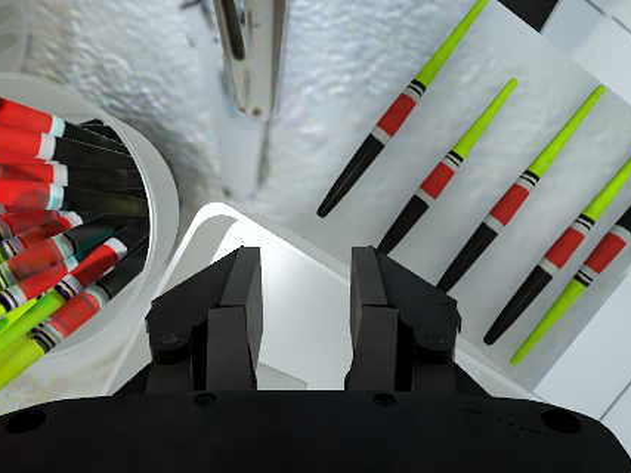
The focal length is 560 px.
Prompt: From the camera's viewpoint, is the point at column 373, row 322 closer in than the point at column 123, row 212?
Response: Yes

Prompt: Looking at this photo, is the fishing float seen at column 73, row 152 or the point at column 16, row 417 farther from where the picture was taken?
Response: The fishing float seen at column 73, row 152 is more distant.

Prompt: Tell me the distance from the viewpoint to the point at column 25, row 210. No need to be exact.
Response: The point at column 25, row 210 sits about 8 inches away.

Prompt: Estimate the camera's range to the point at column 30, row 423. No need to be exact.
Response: Somewhere near 3 inches.

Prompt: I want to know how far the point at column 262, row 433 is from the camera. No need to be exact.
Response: Estimated at 3 inches.

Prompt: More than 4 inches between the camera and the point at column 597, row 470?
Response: No

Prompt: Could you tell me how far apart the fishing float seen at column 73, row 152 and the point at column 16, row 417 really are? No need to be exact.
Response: Roughly 6 inches.

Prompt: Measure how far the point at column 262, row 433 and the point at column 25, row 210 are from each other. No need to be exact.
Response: It's about 7 inches.

